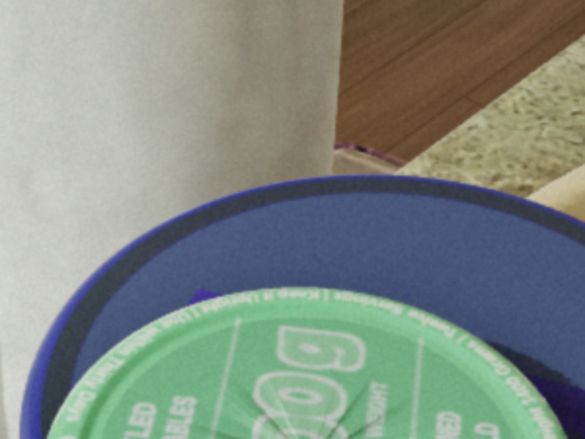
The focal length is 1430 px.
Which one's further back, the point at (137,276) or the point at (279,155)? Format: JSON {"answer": "point at (279,155)"}
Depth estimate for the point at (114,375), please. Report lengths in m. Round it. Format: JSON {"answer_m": 0.19}
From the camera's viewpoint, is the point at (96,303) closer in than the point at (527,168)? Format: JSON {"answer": true}
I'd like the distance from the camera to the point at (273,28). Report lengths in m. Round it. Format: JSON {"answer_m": 0.30}
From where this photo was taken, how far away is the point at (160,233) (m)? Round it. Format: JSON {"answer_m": 0.25}
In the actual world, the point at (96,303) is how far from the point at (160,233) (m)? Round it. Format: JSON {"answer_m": 0.02}
